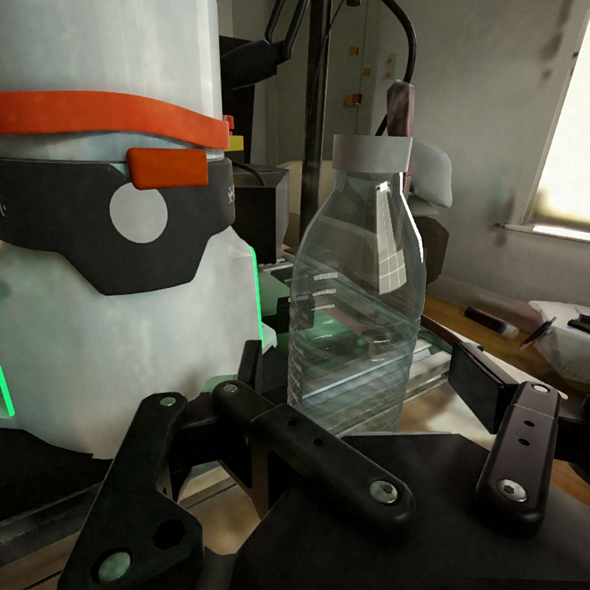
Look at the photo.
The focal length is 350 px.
Prompt: what in-plane offset gets the end effector aligned with the point at (264, 349) in the wrist cam view
Use mm. Use a full sentence.
Response: The gripper is lined up with the point at (264, 349) once it moves 48 millimeters to the left and 41 millimeters down.

Prompt: what in-plane offset gets the end effector aligned with the point at (293, 24) in the wrist cam view
Use mm. Use a full sentence.
Response: The gripper is lined up with the point at (293, 24) once it moves 26 millimeters to the left and 167 millimeters up.

Prompt: what in-plane offset gets the end effector aligned with the point at (447, 389) in the wrist cam view
Use mm. Use a full sentence.
Response: The gripper is lined up with the point at (447, 389) once it moves 109 millimeters to the right and 96 millimeters down.

Prompt: How far must I push the gripper forward so the fingertips line up with the point at (447, 389) (mm)? Use a full sentence.
Response: Depth-wise, along the approach, the point at (447, 389) lies in front of the fingers by 107 millimeters.

